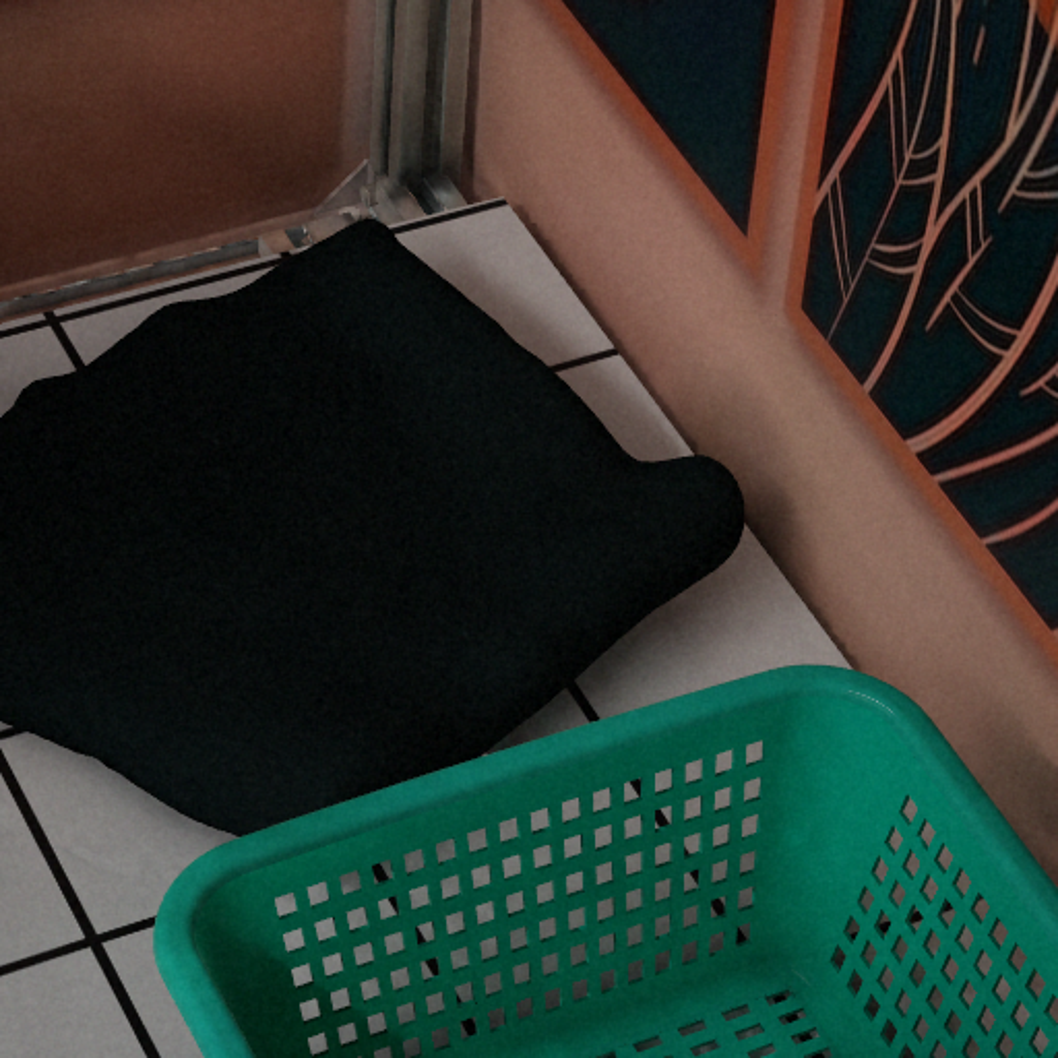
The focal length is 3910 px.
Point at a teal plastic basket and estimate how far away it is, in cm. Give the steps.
Location: (804, 873)
Edges: (194, 860), (1036, 860)
Apparent size = 1036 - 194 = 842 px
Actual size ~ 25.9 cm
Distance = focal length * actual size / apparent size = 3910 * 25.9 / 842 = 120.3 cm
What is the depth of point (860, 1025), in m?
1.282
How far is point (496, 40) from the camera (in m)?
1.585
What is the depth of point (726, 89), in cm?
139.7
